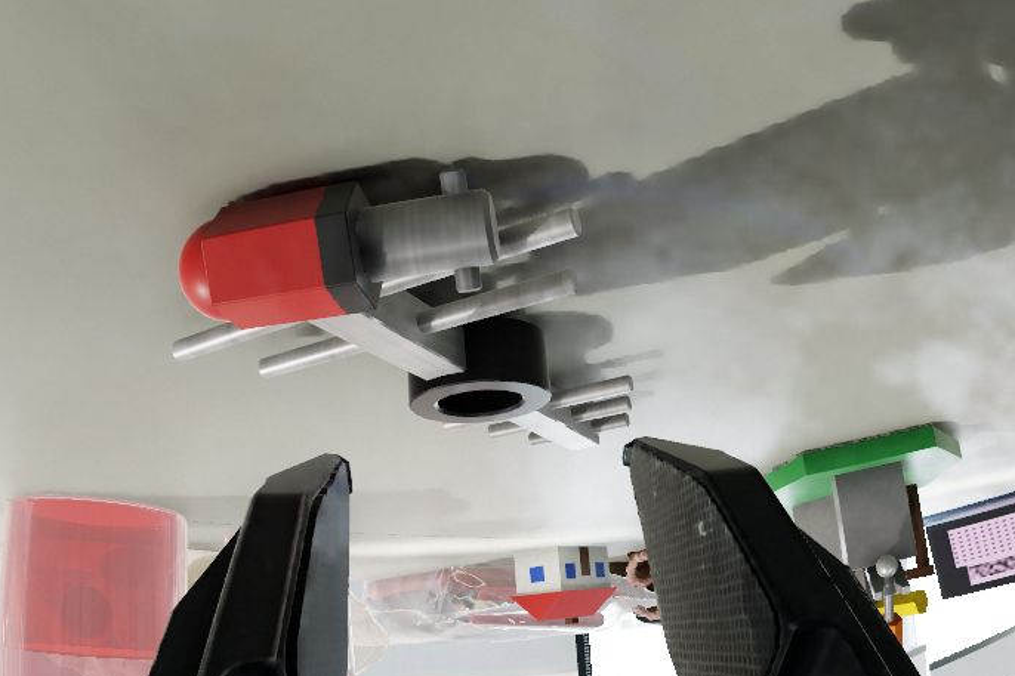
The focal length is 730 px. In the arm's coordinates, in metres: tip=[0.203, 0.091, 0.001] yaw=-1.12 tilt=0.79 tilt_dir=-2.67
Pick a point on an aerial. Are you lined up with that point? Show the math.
Aerial: pixel (490, 351)
Going straight down, the gripper lands at: (480, 294)
Gap right in the image ≈ 0.001 m
Gap up in the image ≈ -0.006 m
Image right, in the arm's axes = (cos(yaw), sin(yaw)) = (cos(-1.12), sin(-1.12)) = (0.436, -0.900)
Image up, in the arm's axes = (-sin(yaw), cos(yaw)) = (0.900, 0.436)
Move = gap right * image right + gap up * image up = 0.001 * (0.436, -0.900) + (-0.006) * (0.900, 0.436) = (-0.005, -0.004) m
New position = tip + move = (0.203, 0.091) + (-0.005, -0.004) = (0.198, 0.087) m
Length of the move = sqrt((-0.005)^2 + (-0.004)^2) = 0.006 m
Lined up (within 0.02 m)? 0.006 < 0.02, so yes
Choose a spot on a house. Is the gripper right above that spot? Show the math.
House: pixel (565, 596)
Going straight down, the gripper lands at: (480, 294)
Gap right in the image ≈ 0.083 m
Gap up in the image ≈ -0.437 m
Image right, in the arm's axes = (cos(yaw), sin(yaw)) = (cos(-1.12), sin(-1.12)) = (0.436, -0.900)
Image up, in the arm's axes = (-sin(yaw), cos(yaw)) = (0.900, 0.436)
Move = gap right * image right + gap up * image up = 0.083 * (0.436, -0.900) + (-0.437) * (0.900, 0.436) = (-0.357, -0.265) m
New position = tip + move = (0.203, 0.091) + (-0.357, -0.265) = (-0.154, -0.174) m
Length of the move = sqrt((-0.357)^2 + (-0.265)^2) = 0.445 m
Lined up (within 0.02 m)? 0.445 >= 0.02, so no
